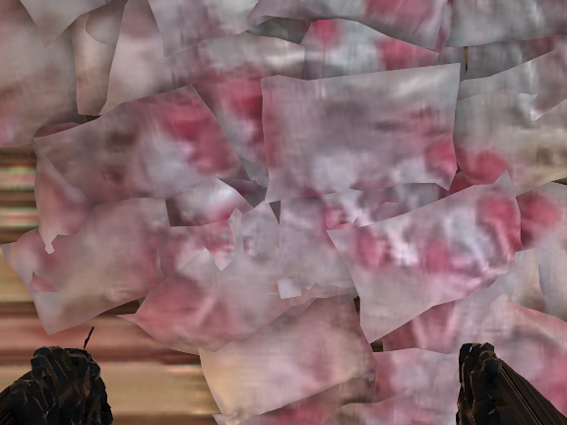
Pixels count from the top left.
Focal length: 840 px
Question: Length of the straight line joining the spot at (467, 26) and the thin mottled wrapper located at (178, 249) in centimetres?
Answer: 8.4 cm

Question: The spot at (354, 62) is how far from the spot at (373, 300) in centimetres?
Answer: 5.4 cm

Question: How far does the thin mottled wrapper located at (178, 249) lie from the point of view of this shot in centimetres?
Answer: 19.9 cm

Question: I'm checking: the spot at (182, 131) further than 10 cm from the camera?
Answer: yes

Question: The spot at (467, 26): less than 40 cm from camera?
Answer: yes

Question: Which is farther out, the spot at (265, 94) or the spot at (31, 188)?
Answer: the spot at (31, 188)

